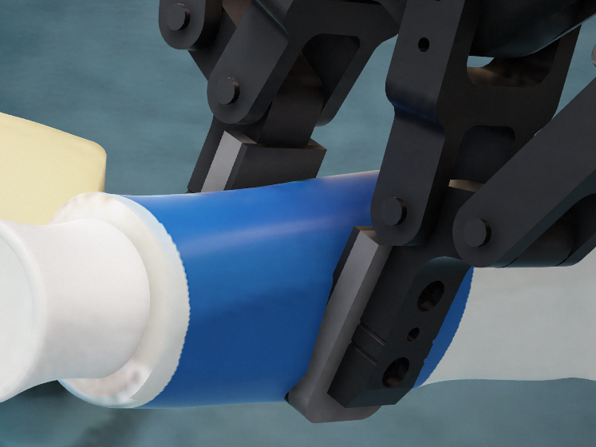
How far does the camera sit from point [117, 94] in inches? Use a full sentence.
The distance between the lens and point [117, 94] is 31.2 inches.
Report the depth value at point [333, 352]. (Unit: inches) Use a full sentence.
Looking through the camera, point [333, 352] is about 19.5 inches away.
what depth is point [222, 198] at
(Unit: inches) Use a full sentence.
From the viewpoint of this photo, point [222, 198] is 19.2 inches away.
